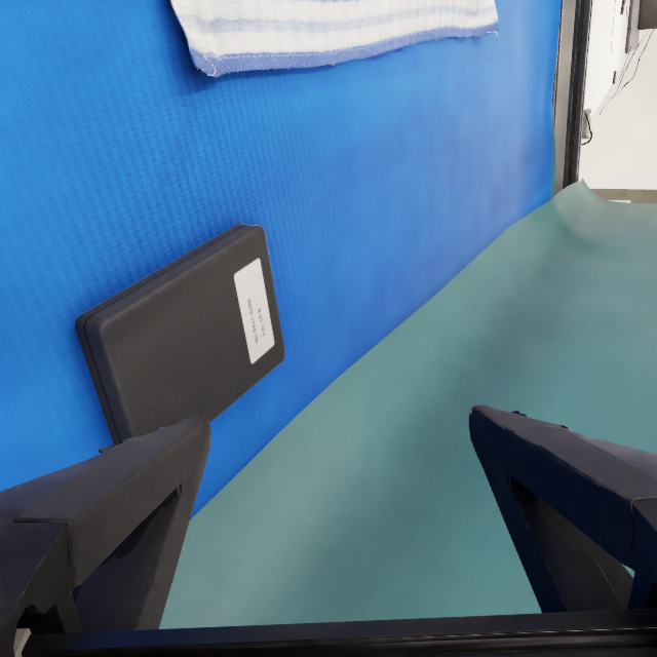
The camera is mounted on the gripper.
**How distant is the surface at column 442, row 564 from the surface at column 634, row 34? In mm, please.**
1429 millimeters.

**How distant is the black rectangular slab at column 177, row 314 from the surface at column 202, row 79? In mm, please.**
94 millimeters.

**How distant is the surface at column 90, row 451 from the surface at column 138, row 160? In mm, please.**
106 millimeters.

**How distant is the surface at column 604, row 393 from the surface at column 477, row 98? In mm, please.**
262 millimeters.

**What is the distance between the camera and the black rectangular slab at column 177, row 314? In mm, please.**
243 millimeters.

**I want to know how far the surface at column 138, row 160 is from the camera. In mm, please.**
234 millimeters.

